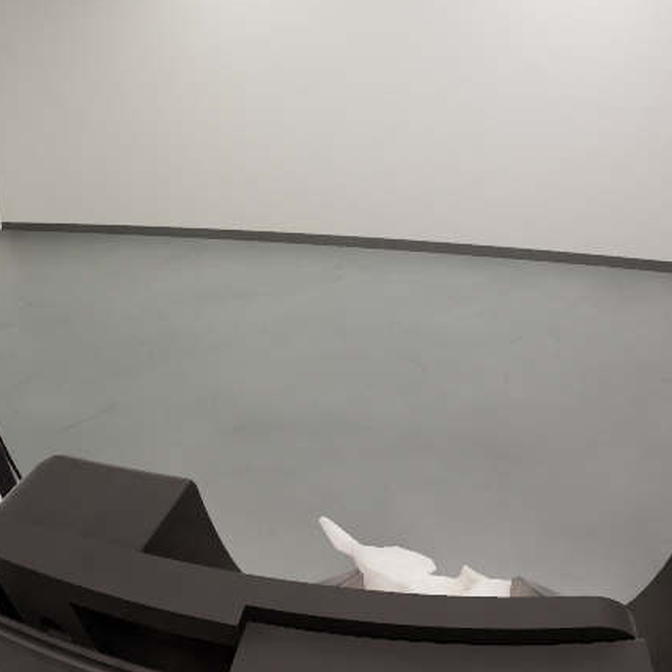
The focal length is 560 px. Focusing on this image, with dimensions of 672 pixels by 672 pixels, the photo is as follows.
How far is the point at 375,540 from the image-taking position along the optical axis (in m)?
1.658

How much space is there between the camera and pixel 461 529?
5.471 feet

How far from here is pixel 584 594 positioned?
1.366 meters

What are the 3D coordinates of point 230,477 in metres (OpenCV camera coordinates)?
(-0.386, 0.505, 1.962)

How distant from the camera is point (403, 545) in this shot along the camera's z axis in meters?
1.630

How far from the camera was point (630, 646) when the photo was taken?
3.2cm

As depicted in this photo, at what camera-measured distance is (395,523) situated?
1720mm

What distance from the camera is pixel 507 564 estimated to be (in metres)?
1.515

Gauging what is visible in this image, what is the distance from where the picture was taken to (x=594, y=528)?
159.2cm

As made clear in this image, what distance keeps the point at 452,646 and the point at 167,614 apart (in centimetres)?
2.1

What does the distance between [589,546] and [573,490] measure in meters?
0.275

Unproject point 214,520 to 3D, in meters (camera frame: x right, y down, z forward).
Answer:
(-0.410, 0.601, 1.766)

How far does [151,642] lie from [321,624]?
1.8cm

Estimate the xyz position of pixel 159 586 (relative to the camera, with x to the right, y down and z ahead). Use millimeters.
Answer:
(-14, 19, 39)

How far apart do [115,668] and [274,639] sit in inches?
0.61

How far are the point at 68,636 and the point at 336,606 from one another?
0.094 ft

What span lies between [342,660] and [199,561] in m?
0.024

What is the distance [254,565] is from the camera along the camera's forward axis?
1.585 m
